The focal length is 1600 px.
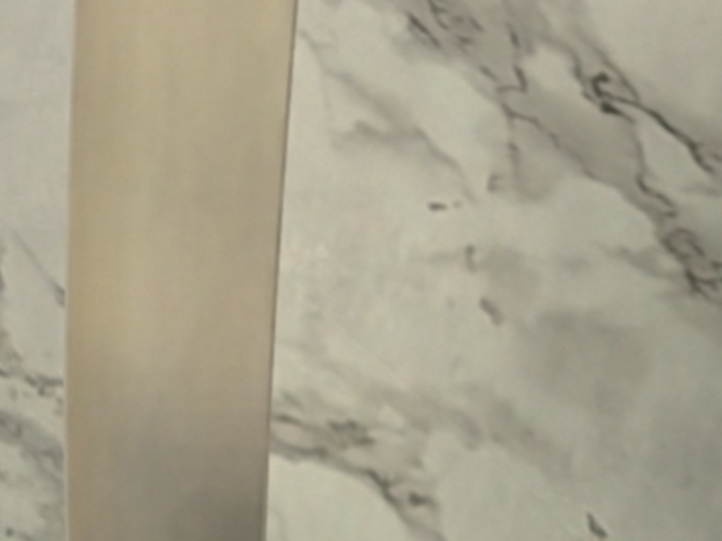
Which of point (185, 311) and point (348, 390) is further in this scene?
point (348, 390)

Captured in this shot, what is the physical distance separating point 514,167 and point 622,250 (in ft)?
0.097

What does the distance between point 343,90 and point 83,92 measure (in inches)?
10.33

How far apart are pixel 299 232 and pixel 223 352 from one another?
0.890 feet

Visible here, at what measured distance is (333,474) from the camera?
0.374m

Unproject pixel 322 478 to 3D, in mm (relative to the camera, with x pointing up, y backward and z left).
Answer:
(-49, -375, 9)

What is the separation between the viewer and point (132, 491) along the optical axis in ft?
0.330

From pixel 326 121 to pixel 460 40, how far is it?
0.116 feet

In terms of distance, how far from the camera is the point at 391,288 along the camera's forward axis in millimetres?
363

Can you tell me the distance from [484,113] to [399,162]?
0.022 meters

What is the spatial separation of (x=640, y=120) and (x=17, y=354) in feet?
0.524

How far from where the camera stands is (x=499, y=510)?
36.5 cm

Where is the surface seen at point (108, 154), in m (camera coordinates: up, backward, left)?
(0.007, -0.097, 0.015)

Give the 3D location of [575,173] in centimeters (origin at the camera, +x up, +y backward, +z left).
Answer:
(2.1, -34.9, -4.6)

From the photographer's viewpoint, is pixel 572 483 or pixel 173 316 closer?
pixel 173 316

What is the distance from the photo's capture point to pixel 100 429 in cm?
10.1

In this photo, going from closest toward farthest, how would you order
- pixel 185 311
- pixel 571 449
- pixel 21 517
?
pixel 185 311 < pixel 571 449 < pixel 21 517

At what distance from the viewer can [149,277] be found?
0.097m

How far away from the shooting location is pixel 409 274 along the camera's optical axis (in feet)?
1.187

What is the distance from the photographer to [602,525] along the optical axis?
36.0 cm

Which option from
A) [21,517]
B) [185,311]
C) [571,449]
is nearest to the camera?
[185,311]

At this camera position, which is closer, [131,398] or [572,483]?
[131,398]

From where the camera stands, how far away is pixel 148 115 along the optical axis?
0.312 feet
